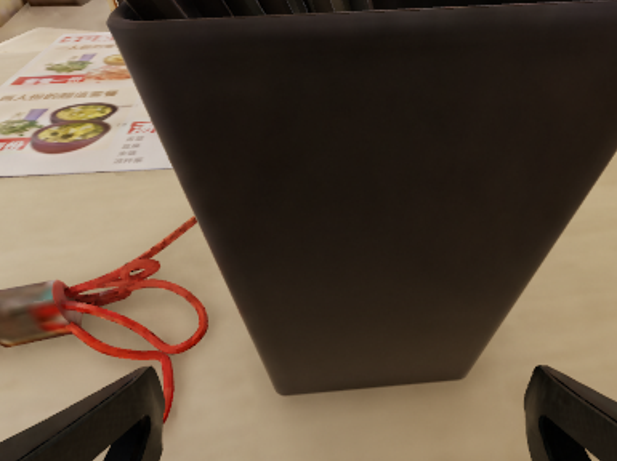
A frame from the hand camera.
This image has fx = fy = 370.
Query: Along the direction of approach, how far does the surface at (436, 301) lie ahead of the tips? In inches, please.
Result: It's 0.7 in.
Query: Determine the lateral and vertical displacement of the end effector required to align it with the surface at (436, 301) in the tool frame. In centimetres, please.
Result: The gripper should go 2.7 cm right and 1.4 cm up.
